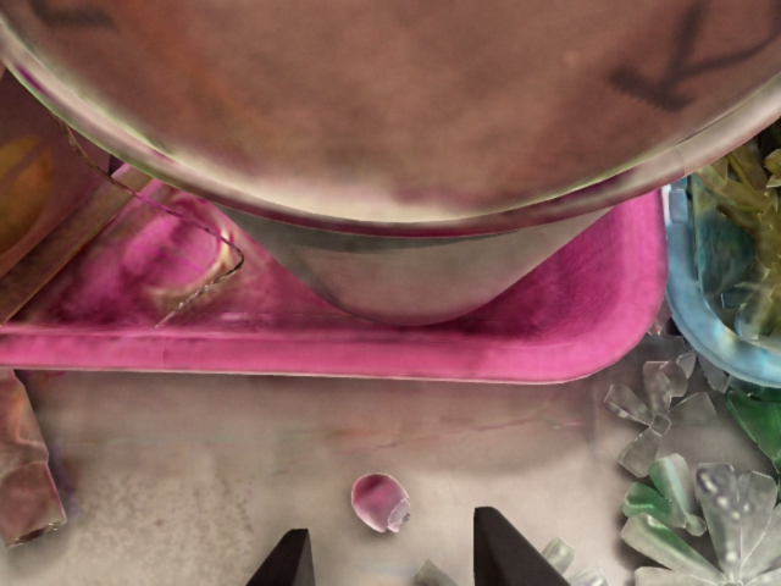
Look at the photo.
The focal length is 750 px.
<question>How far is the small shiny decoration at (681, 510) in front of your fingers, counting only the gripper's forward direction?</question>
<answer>0.5 in</answer>
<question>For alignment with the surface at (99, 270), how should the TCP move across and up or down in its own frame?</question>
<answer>left: 2.1 in, then up: 1.1 in</answer>
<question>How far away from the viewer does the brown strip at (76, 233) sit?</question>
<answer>4.5 in</answer>
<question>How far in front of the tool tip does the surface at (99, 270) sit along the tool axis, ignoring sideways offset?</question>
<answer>1.7 in</answer>
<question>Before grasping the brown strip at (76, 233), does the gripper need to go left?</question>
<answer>yes</answer>
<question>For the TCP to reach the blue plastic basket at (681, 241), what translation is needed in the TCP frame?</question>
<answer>right: 1.8 in, then up: 1.6 in, then forward: 0.9 in</answer>
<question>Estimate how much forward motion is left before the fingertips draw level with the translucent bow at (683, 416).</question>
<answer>0.9 in</answer>
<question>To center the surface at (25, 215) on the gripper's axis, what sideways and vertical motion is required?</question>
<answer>left: 2.1 in, then up: 1.8 in</answer>
